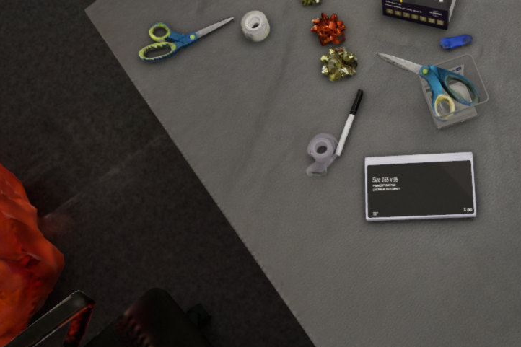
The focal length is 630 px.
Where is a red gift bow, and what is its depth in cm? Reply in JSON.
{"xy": [330, 24], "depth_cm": 123.5}
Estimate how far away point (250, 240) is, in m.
1.175
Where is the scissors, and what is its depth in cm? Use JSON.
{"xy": [437, 76], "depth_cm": 112.0}
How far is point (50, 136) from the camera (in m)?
2.149
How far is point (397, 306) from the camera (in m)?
1.100
